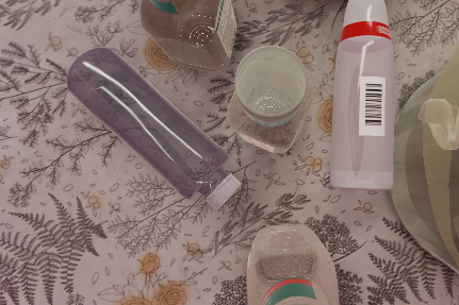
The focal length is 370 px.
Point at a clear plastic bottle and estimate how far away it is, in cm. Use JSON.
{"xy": [296, 269], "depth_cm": 22.4}
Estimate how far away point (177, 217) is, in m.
0.364
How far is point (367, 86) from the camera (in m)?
0.310
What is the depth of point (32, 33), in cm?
36.8
